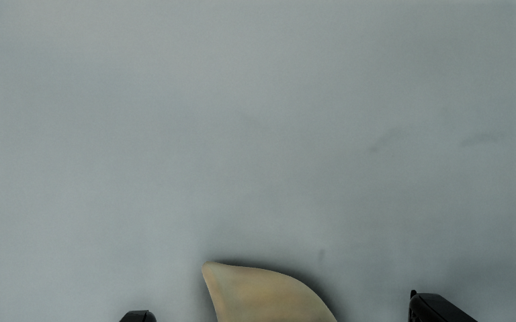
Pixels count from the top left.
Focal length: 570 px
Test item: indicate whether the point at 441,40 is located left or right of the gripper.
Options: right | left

right

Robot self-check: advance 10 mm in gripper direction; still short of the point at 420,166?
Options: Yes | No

Yes

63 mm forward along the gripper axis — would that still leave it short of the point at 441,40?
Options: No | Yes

No

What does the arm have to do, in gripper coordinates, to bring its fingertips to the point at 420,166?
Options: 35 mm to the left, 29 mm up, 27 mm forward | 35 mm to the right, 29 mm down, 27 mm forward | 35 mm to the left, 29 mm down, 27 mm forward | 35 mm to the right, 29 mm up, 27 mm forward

35 mm to the right, 29 mm up, 27 mm forward

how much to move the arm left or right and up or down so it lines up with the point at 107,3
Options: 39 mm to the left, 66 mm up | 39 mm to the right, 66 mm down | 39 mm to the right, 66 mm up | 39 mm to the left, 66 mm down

39 mm to the left, 66 mm up

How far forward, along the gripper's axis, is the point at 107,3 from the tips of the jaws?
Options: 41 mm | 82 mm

41 mm

